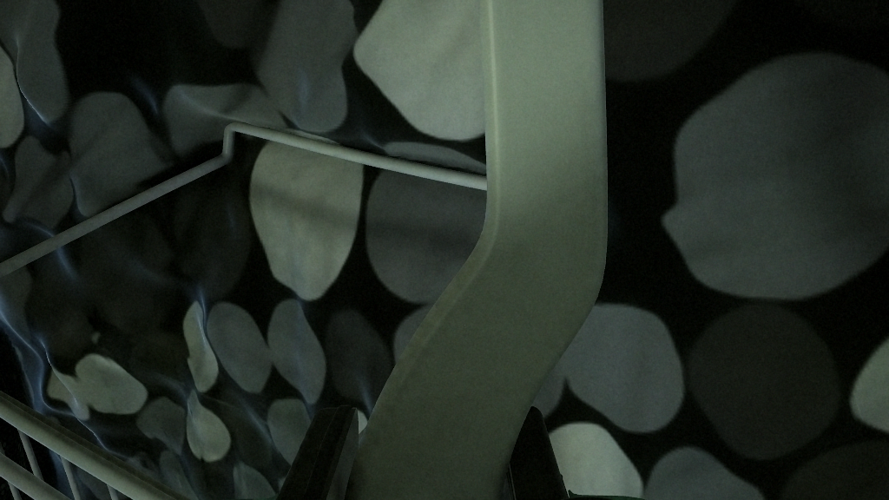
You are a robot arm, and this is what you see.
1. Work out how much the end effector should move sideways and vertically to point at the wire shelf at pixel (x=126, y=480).
(A) 9.1 centimetres to the left, 5.3 centimetres down
(B) 9.1 centimetres to the right, 5.3 centimetres up
(C) 9.1 centimetres to the left, 5.3 centimetres up
(D) 9.1 centimetres to the right, 5.3 centimetres down
A
2. The white wire rack at pixel (x=53, y=245): nearer than 10 centimetres to the end effector's fingertips?
(A) No
(B) Yes
A
3. Would a 20 centimetres advance of the TCP along its approach vector fall short of the wire shelf?
(A) No
(B) Yes
A
